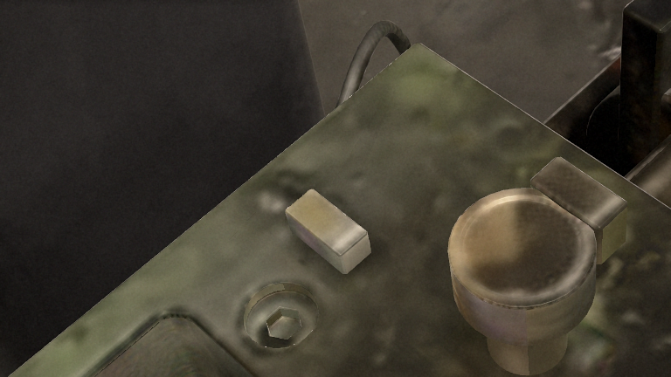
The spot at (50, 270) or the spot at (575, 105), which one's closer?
The spot at (575, 105).
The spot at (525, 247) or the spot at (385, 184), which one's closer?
The spot at (525, 247).
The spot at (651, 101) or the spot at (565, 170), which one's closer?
The spot at (565, 170).
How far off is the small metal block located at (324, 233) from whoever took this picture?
296 mm.
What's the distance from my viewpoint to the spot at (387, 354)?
286 mm.
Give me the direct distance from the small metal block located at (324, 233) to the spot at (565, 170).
60 mm.
